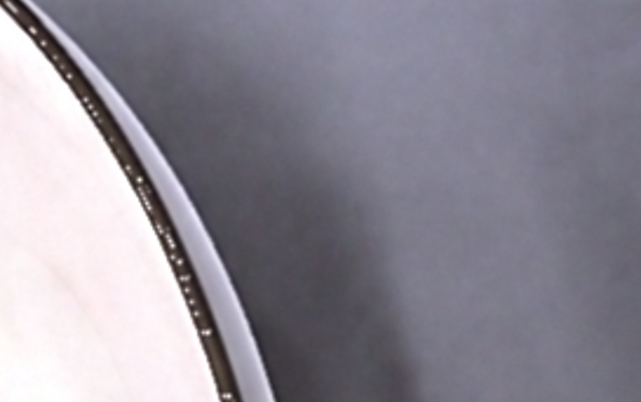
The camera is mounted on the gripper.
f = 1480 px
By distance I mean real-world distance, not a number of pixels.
Measure the spot at pixel (336, 245) to the spot at pixel (613, 69), straight line.
5.1 cm

Measure the spot at pixel (376, 344) to the spot at pixel (320, 76), straight line.
4.2 cm

Measure the spot at pixel (616, 240) to the spot at pixel (29, 311), straight line.
8.0 cm

